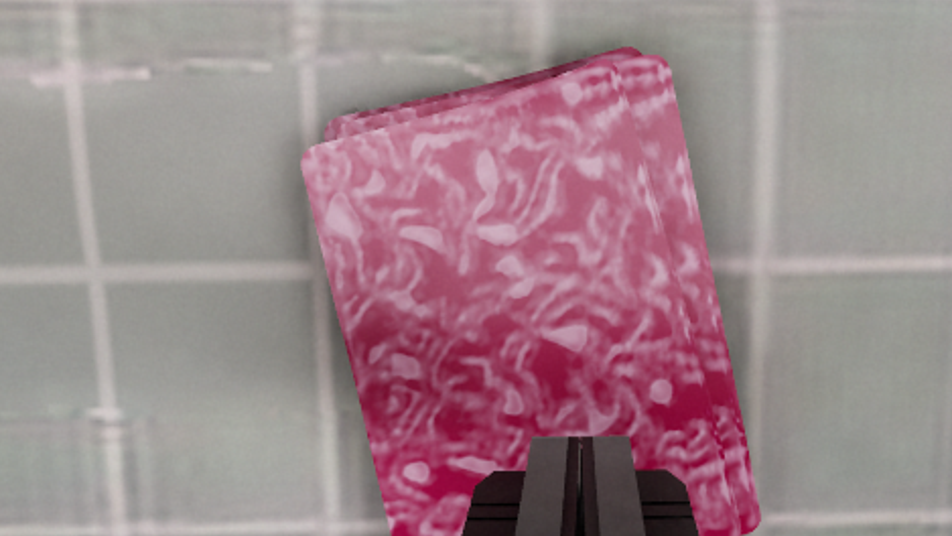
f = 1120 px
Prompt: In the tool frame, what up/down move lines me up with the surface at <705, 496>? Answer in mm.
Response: Down 14 mm.

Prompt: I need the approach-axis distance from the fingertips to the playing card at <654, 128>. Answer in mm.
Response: 43 mm.

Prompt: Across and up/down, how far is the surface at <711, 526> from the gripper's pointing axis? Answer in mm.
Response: Right 23 mm, then down 20 mm.

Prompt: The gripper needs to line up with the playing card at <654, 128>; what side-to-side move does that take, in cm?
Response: Right 1.3 cm.

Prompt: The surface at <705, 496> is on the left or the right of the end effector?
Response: Right.

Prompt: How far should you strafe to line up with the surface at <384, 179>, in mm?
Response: Left 32 mm.

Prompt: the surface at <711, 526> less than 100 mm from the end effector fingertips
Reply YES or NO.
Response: YES.

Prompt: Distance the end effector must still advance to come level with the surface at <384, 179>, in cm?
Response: 4.1 cm.

